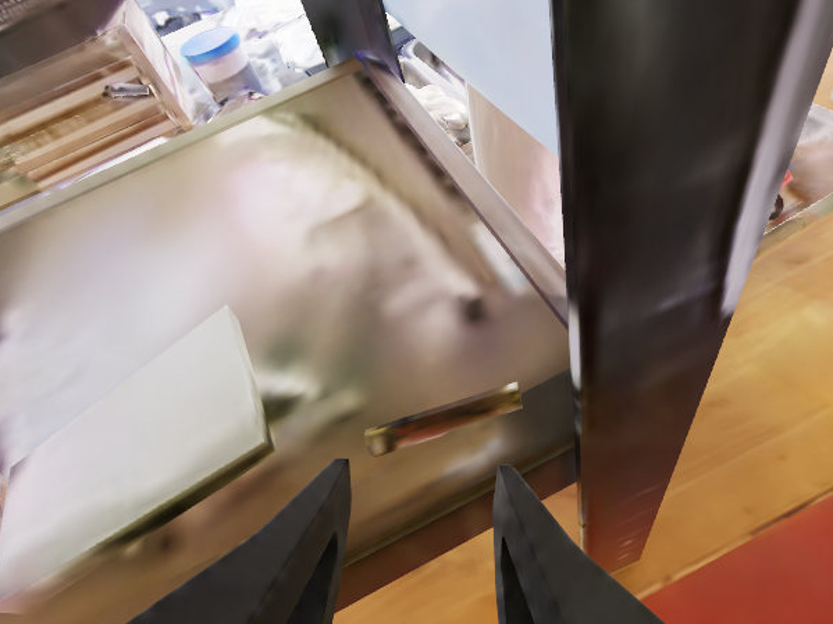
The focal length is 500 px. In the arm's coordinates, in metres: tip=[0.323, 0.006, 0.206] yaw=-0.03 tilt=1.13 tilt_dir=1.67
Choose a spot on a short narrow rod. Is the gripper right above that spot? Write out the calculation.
Short narrow rod: at (398, 437)
Spot straight below the gripper: (530, 620)
Gap right in the picture ~ -0.018 m
Gap up in the picture ~ 0.026 m
Picture right, in the arm's axes = (cos(yaw), sin(yaw)) = (cos(-0.03), sin(-0.03)) = (1.000, -0.030)
Picture up, in the arm's axes = (-sin(yaw), cos(yaw)) = (0.030, 1.000)
Move = gap right * picture right + gap up * picture up = -0.018 * (1.000, -0.030) + 0.026 * (0.030, 1.000) = (-0.017, 0.027) m
New position = tip + move = (0.323, 0.006) + (-0.017, 0.027) = (0.306, 0.033) m
Distance to move = sqrt((-0.017)**2 + 0.027**2) = 0.032 m
Lined up (within 0.02 m)? 0.032 >= 0.02, so no
